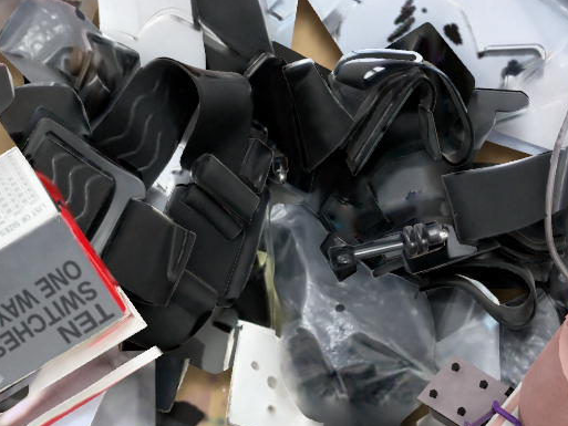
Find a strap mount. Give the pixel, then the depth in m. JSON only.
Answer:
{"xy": [285, 111], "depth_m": 1.207}

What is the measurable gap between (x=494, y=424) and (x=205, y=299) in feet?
0.718

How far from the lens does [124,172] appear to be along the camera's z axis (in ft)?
3.726

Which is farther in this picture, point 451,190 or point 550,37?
point 550,37

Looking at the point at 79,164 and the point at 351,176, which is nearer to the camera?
the point at 79,164

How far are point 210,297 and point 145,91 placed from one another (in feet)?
0.342

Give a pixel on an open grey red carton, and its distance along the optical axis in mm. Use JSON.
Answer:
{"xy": [31, 302], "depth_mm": 1070}

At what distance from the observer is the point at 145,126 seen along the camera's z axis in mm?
1153

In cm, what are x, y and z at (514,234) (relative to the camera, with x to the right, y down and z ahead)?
(11.5, 1.1, 120.1)

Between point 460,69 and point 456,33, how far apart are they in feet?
0.093

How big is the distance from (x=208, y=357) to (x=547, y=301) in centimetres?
17.5

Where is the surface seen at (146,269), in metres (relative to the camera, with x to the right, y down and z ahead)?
(-0.064, 0.027, 1.124)

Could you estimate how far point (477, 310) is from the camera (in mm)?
1206

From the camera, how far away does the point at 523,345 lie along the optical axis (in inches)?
47.87

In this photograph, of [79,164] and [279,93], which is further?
[279,93]

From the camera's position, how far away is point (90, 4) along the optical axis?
48.09 inches

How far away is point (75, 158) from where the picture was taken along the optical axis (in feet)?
3.683

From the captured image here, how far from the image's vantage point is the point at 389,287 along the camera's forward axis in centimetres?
120.1

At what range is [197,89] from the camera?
114.9 cm
